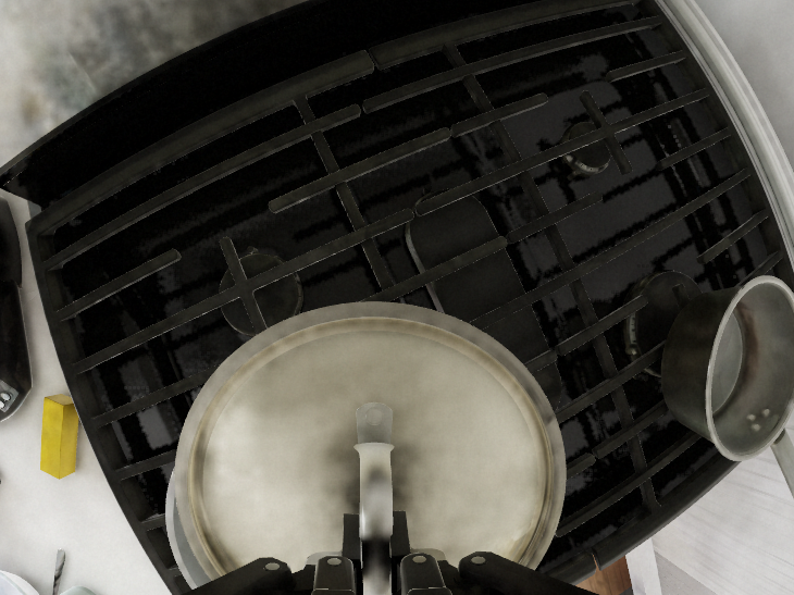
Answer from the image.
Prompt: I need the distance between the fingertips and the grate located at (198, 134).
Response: 330 mm

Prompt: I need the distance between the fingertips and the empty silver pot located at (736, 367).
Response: 402 mm

